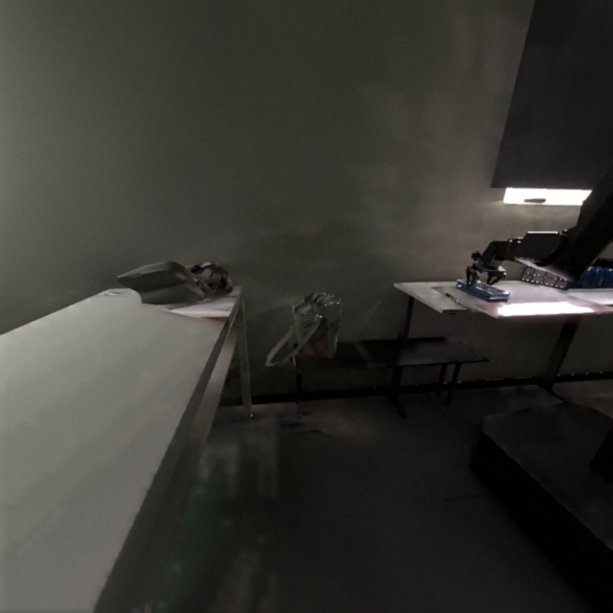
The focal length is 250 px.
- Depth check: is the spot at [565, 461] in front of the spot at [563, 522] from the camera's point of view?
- no
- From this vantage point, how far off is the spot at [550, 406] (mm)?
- 1108 mm
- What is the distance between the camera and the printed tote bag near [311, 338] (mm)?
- 1159 mm
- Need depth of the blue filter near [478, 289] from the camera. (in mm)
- 1005 mm
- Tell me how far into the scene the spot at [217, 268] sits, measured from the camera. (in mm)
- 1087 mm
